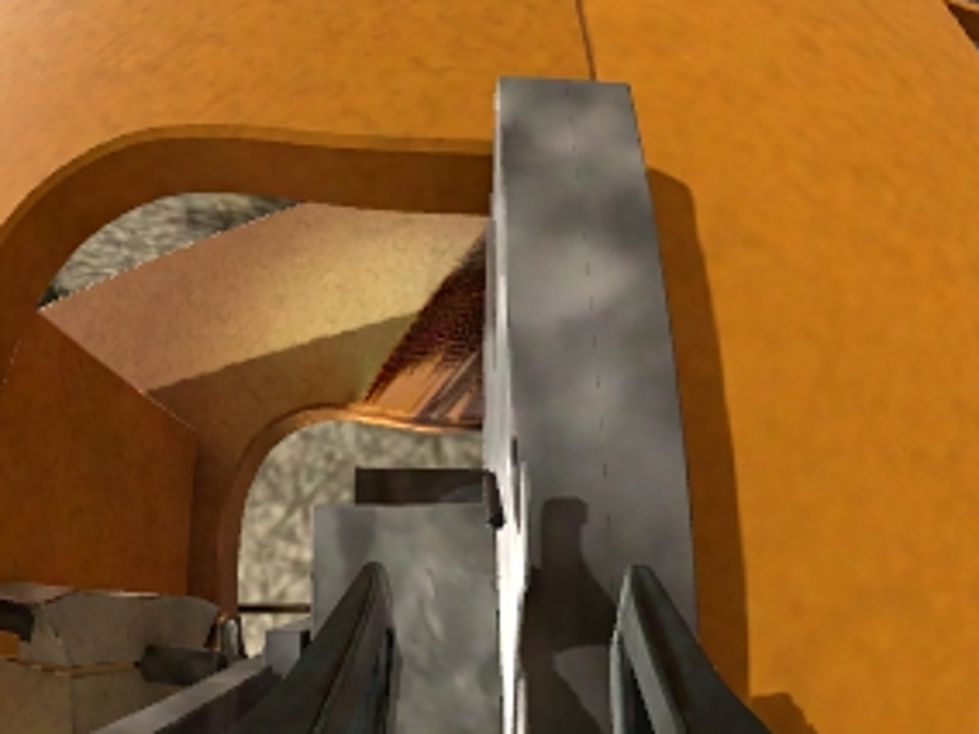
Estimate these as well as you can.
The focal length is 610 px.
Query: Where is point (77, 435) left-right relative to the gripper fingers, and how far?
A: right 13in
B: left 13in
Result: B
Query: You're trying to reach point (777, 453). Move left or right?
A: left
B: right
Result: B
Query: How far is point (77, 435) beyond where the jaws currently end, along the gripper axis?
A: 13in
B: 8in
Result: B
